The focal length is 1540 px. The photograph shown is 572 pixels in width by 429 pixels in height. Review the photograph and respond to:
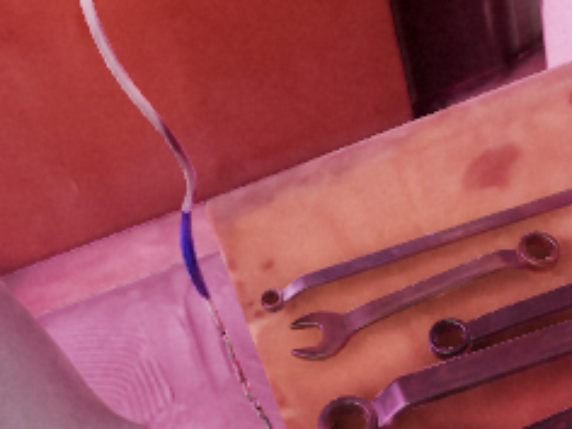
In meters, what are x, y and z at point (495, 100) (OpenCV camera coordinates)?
(0.105, -0.057, 0.769)

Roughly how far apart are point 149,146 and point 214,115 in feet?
0.36

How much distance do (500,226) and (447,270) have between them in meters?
0.04

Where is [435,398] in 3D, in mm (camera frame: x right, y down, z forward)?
(64, 79, 656)

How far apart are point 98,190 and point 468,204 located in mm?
1670

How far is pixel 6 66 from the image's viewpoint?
83.65 inches

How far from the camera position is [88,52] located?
215.0cm

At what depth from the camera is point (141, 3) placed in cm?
211.5

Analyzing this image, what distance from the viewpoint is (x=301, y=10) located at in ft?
7.27

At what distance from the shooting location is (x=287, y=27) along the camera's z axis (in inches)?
87.81

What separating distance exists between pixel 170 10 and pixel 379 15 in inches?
12.74

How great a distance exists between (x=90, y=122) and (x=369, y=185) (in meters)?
1.54

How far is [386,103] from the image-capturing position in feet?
7.92

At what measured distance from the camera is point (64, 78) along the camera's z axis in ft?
7.13

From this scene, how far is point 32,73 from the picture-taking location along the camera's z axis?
2149mm

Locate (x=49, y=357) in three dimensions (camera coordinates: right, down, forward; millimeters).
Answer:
(-109, 66, 711)

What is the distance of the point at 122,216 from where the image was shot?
242.2 cm
